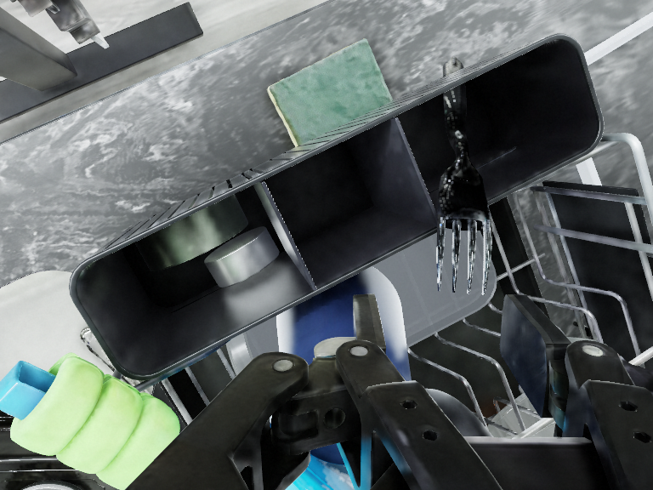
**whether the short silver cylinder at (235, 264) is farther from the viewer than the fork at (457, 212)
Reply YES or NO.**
YES

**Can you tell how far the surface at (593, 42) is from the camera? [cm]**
around 41.7 cm

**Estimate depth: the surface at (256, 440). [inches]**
around 3.9 in

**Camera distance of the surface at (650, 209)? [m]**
around 0.259 m

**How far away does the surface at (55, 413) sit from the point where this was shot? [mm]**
around 175 mm

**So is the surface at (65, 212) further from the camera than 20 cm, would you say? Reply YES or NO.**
YES

